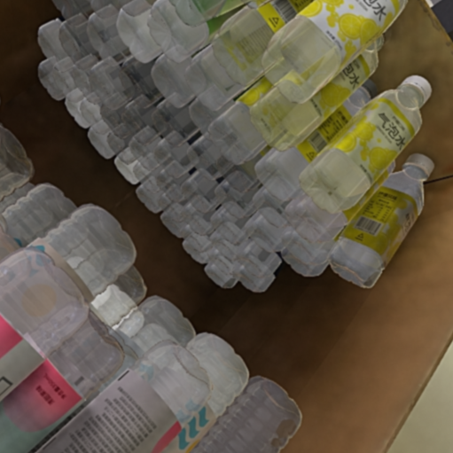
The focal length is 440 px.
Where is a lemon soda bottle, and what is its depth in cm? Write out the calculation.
Position in the image: (403, 199)
Edges: (344, 279), (424, 155)
Span in the image = √((424 - 344)² + (279 - 155)²) = 148 px
True span ≈ 17.1 cm
Distance from the camera = focal length · true span / span in the image = 440 · 17.1 / 148 = 50.8 cm
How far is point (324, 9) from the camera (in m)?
0.340
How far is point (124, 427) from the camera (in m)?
0.276
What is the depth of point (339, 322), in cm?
49.5
